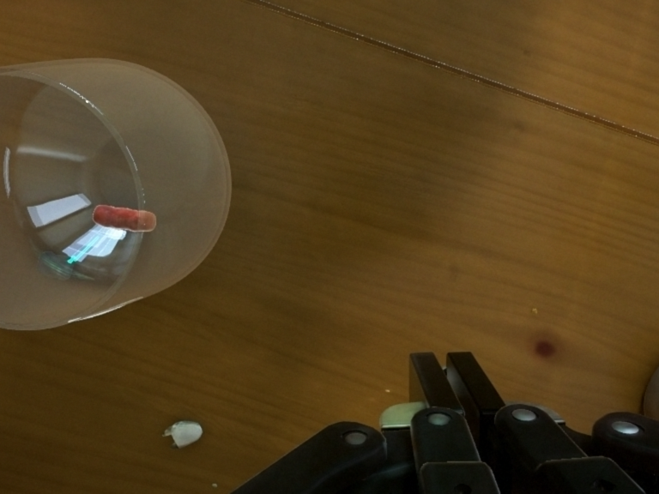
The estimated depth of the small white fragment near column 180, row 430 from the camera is 10.7 inches.
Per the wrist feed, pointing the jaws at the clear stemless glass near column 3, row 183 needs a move up.
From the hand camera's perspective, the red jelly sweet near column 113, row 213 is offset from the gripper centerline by 1.5 inches up.
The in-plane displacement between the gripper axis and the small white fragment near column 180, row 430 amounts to 4.1 inches left and 2.7 inches down.
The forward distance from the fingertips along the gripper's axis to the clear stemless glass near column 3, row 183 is 2.5 inches.
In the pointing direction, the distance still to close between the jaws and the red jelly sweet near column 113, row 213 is 3.2 inches.
